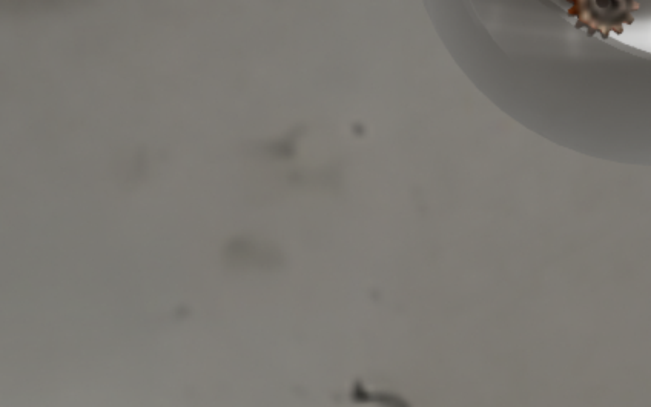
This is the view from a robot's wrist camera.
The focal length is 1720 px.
1. Distance from point (106, 162) to point (340, 137) (cm)? Tell me briefly.
The real-world distance between point (340, 137) and point (106, 162) is approximately 3.8cm.
2. I want to know how far point (602, 168) is from the camera. Answer in cm. Tell me briefly.
From the lens, point (602, 168) is about 27.7cm away.
3. the depth at point (106, 162) (cm)? Tell me briefly.
Measured from the camera, point (106, 162) is 28.2cm away.
4. distance from camera to point (194, 387) (cm)? Tell me briefly.
The estimated depth of point (194, 387) from the camera is 27.7cm.
5. Estimate the camera's range to point (181, 29). Answer in cm. Tell me briefly.
The z-distance from the camera to point (181, 29) is 28.3cm.
6. Estimate the true distance between point (602, 168) and point (194, 387). Answer in cm. Tell me briefly.
The segment joining point (602, 168) and point (194, 387) has a length of 7.5cm.
